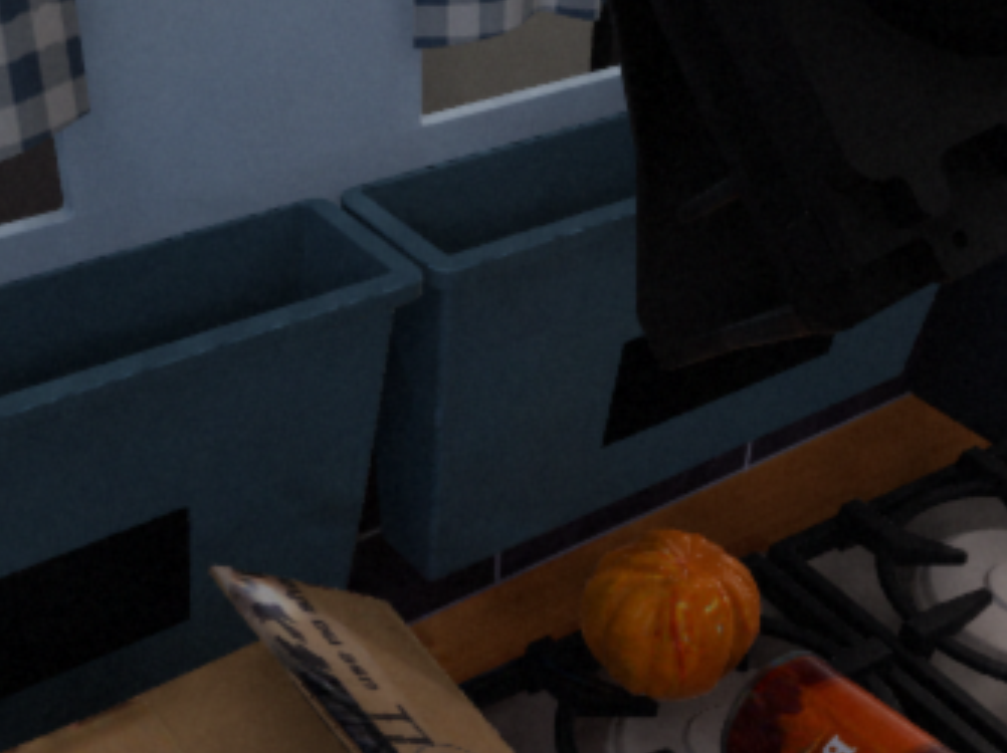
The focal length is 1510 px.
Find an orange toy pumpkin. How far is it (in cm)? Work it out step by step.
Location: (679, 609)
Edges: (609, 553), (729, 672)
Size in the image = sqrt((729 - 609)^2 + (672 - 553)^2) = 169 px
Physical size: about 5.4 cm
Depth = focal length * physical size / size in the image = 1510 * 5.4 / 169 = 48.2 cm
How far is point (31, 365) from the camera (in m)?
0.399
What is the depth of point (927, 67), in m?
0.183
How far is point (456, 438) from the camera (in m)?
0.457
